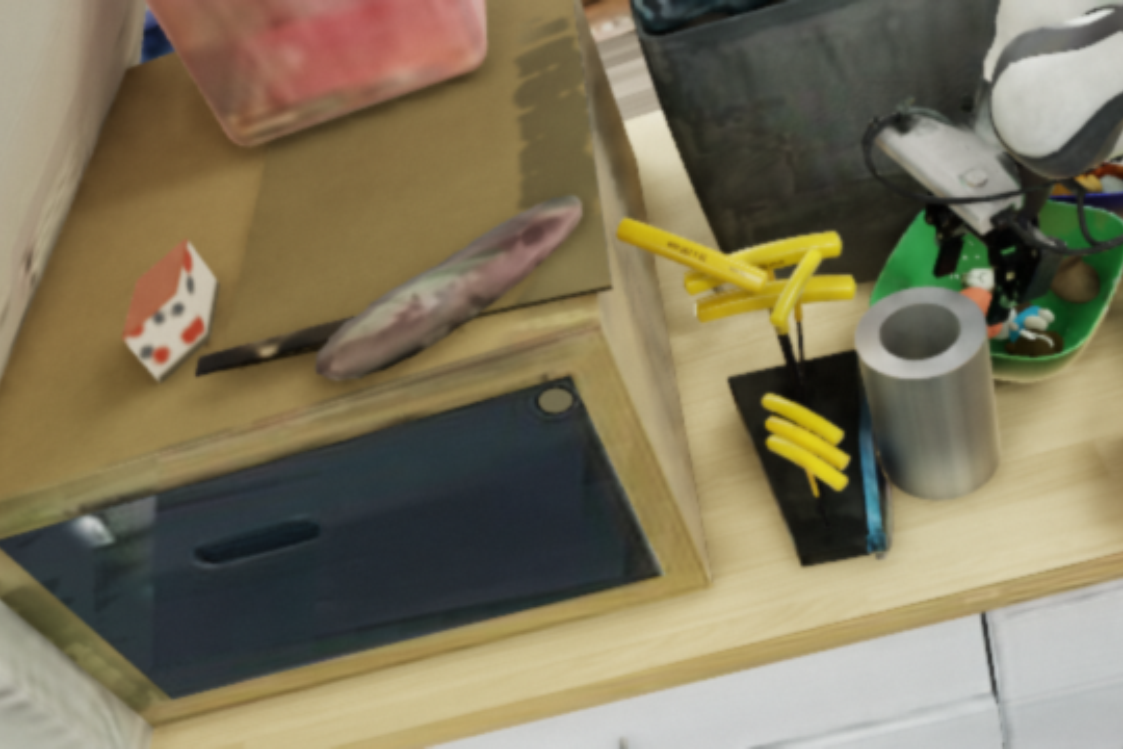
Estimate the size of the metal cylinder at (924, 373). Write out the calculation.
Real size ≈ 18.4 cm
Opposite edges: (915, 287), (939, 501)
Size in the image = √((939 - 915)² + (501 - 287)²) = 215 px
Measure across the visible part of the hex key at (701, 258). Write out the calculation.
Real size ≈ 13.3 cm
Opposite edges: (618, 226), (767, 284)
Size in the image = √((767 - 618)² + (284 - 226)²) = 160 px
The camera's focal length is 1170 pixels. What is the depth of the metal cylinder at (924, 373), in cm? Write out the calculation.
Depth = focal length · real size / size in the image = 1170 · 18.4 / 215 = 100.1 cm
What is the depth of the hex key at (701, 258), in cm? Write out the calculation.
Depth = focal length · real size / size in the image = 1170 · 13.3 / 160 = 97.3 cm
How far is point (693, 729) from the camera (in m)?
1.07
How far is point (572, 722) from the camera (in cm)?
104.3
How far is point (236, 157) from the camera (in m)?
1.11
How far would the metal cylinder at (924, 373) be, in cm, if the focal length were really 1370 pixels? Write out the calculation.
Depth = focal length · real size / size in the image = 1370 · 18.4 / 215 = 117.2 cm
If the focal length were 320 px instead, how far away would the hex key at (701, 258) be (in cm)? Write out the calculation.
Depth = focal length · real size / size in the image = 320 · 13.3 / 160 = 26.6 cm
